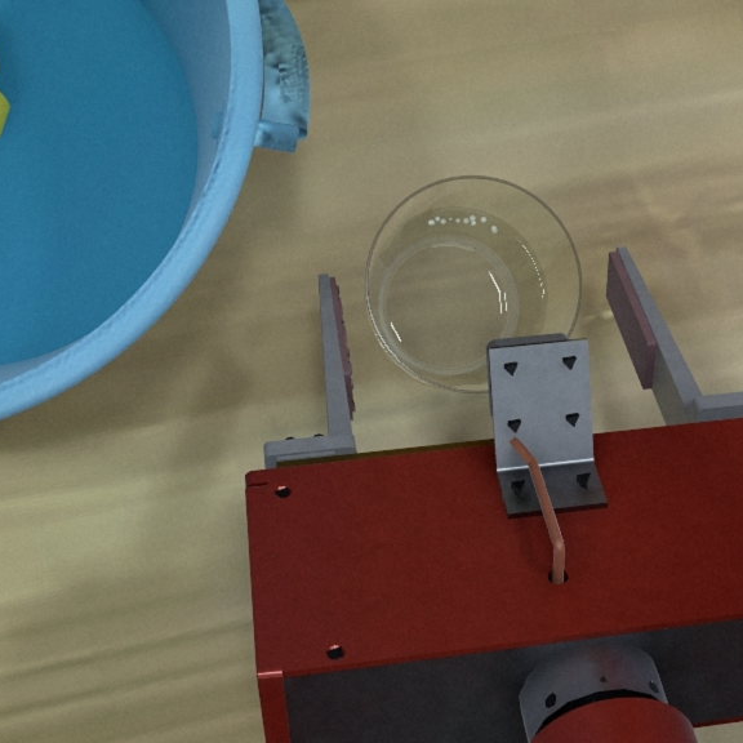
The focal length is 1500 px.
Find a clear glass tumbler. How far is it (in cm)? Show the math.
Location: (476, 237)
Edges: (376, 343), (559, 218)
Size in the image = √((559 − 376)² + (343 − 218)²) = 222 px
Real size ≈ 7.7 cm
Depth = focal length × real size ÷ size in the image = 1500 × 7.7 ÷ 222 = 52.0 cm
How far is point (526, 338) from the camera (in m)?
0.41
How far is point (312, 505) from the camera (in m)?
0.40
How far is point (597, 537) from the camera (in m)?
0.39
